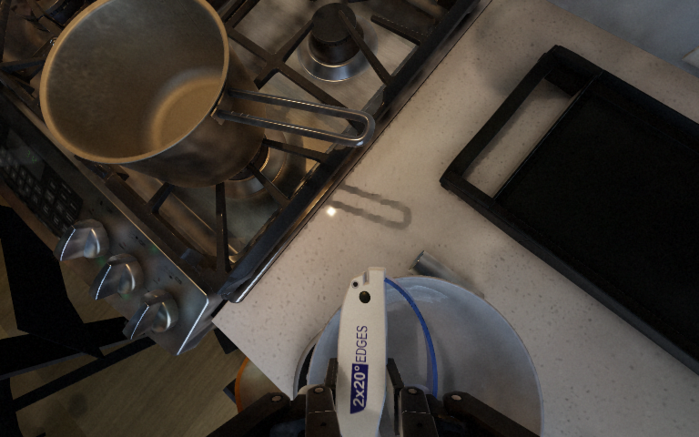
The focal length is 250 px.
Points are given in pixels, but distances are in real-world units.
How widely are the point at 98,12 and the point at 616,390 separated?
25.35 inches

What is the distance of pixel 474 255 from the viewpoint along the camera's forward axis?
1.018ft

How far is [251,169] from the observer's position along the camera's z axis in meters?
0.305

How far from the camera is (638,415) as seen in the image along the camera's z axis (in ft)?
0.880

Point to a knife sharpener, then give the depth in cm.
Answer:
[369,391], 14.9 cm

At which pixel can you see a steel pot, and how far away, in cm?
[150, 62], 29.2 cm

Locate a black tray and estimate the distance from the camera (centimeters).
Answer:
(635, 220), 28.5 centimeters

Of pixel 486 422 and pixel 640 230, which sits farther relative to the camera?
pixel 640 230

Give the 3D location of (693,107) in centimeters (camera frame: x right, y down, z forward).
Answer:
(43.0, -13.8, 31.8)

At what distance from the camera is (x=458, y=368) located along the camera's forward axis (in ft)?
0.821

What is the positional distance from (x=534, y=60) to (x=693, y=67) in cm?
18.3

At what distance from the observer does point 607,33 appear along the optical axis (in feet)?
1.130

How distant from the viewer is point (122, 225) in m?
0.324

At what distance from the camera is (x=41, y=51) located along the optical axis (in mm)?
403

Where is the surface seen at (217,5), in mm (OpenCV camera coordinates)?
(-220, -357, 425)

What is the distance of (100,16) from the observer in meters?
0.238

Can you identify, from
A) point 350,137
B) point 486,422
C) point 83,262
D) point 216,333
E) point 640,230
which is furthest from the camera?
point 216,333

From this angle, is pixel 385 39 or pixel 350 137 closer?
pixel 350 137

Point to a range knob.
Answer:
[85, 239]

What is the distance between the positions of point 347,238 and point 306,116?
20.8cm

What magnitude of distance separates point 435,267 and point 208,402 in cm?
139.0
